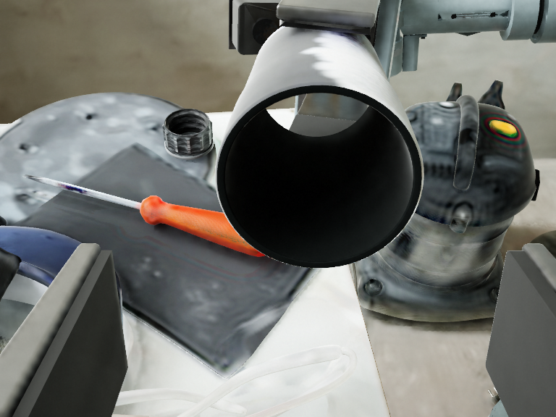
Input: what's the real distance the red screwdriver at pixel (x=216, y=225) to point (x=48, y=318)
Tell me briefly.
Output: Estimated: 37.0 centimeters.
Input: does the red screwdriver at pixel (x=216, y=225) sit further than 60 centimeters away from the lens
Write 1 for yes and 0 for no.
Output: 0
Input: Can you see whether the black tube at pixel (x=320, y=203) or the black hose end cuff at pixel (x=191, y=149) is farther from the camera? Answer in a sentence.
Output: It would be the black hose end cuff.
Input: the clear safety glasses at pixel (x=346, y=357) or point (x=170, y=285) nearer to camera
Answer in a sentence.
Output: The closer one is the clear safety glasses at pixel (x=346, y=357).
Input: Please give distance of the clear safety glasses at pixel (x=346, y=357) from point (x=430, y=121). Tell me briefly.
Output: Roughly 86.8 centimeters.
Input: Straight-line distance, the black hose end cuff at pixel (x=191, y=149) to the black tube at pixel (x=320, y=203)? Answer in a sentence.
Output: My estimate is 37.8 centimeters.
